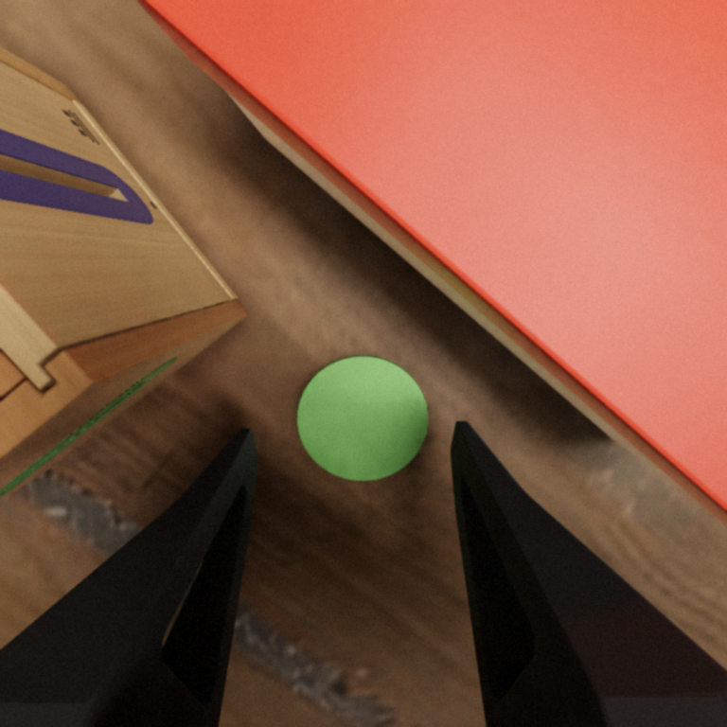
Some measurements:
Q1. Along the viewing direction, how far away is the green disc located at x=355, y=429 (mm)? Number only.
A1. 152

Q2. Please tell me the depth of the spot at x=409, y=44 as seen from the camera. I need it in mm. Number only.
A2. 58

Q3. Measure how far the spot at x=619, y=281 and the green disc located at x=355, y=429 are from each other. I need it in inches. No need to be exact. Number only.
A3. 4

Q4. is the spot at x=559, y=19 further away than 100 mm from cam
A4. No.

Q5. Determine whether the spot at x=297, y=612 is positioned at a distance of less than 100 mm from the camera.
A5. No.

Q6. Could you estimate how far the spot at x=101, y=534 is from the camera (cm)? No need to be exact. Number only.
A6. 16

